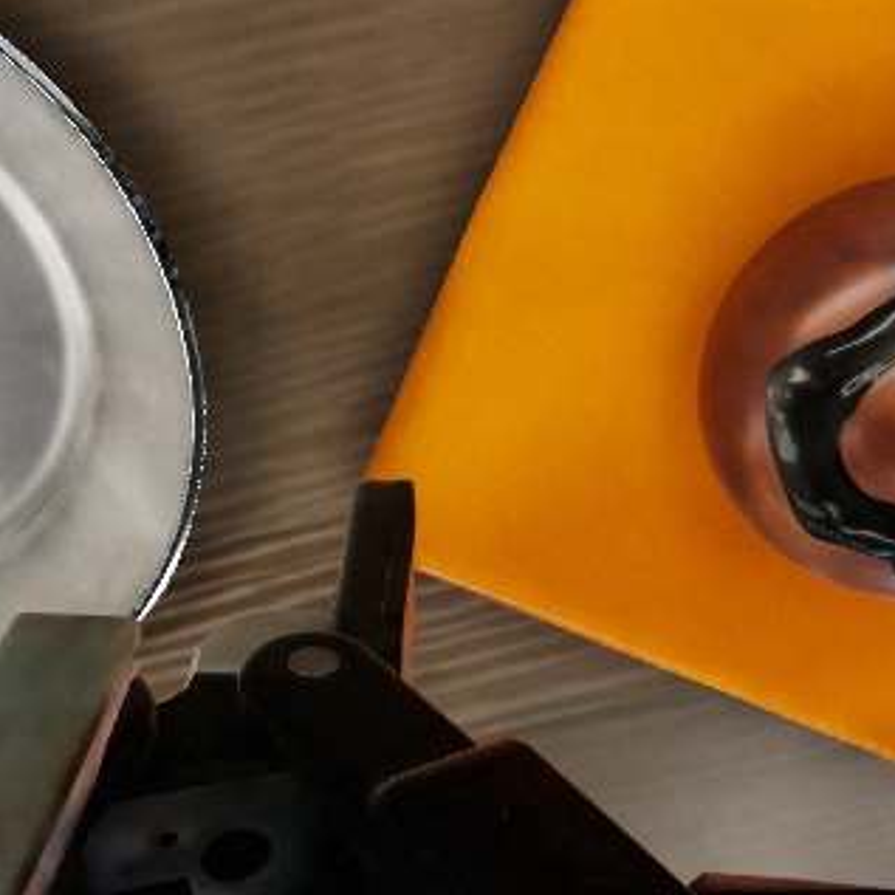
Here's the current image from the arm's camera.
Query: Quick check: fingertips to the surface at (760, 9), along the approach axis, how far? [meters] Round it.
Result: Around 0.05 meters.
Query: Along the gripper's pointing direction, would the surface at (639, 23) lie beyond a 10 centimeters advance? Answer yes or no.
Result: No.
